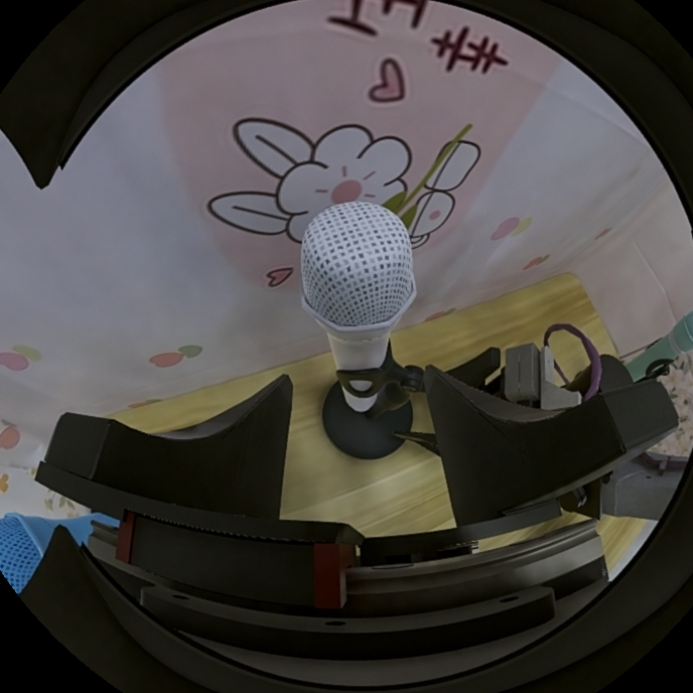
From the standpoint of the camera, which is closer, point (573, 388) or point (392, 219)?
point (392, 219)

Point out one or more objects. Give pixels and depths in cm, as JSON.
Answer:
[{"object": "white microphone", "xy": [351, 238], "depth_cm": 9.3}, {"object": "mint green microphone", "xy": [681, 340], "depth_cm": 19.7}]

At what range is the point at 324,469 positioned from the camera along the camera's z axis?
0.336 m

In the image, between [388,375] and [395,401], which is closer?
[388,375]

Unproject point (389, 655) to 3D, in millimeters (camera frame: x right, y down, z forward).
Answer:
(4, 30, 18)

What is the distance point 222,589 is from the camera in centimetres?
2.4

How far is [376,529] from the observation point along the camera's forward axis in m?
0.315

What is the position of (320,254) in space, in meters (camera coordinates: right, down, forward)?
(-0.009, -0.030, 0.094)

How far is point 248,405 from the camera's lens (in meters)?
0.103

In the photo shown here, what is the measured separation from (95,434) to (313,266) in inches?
3.16

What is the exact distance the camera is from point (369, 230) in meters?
0.095

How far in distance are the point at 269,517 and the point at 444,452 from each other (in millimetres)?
78

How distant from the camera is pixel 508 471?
0.204 feet

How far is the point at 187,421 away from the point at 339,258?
1.108 feet

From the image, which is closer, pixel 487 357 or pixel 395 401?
pixel 395 401

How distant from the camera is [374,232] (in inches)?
3.71

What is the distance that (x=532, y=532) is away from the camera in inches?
12.68

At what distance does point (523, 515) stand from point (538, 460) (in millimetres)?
30
